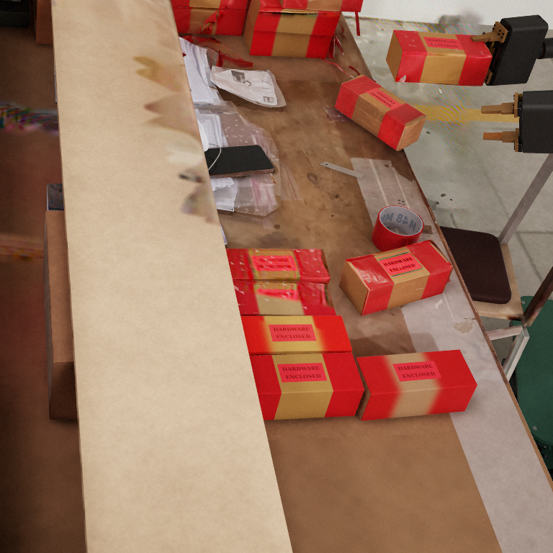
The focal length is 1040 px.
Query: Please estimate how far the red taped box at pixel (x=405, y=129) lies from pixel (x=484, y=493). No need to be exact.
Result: 3 feet
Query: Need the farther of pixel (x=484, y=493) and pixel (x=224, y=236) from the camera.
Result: Pixel (x=224, y=236)
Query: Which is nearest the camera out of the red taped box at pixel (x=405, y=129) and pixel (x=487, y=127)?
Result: The red taped box at pixel (x=405, y=129)
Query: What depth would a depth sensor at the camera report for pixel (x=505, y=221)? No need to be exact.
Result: 11 feet
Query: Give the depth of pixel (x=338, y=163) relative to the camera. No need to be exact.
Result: 7 feet
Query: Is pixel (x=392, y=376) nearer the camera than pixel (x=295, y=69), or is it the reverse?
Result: Pixel (x=392, y=376)
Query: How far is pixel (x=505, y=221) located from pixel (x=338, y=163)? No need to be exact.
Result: 5 feet
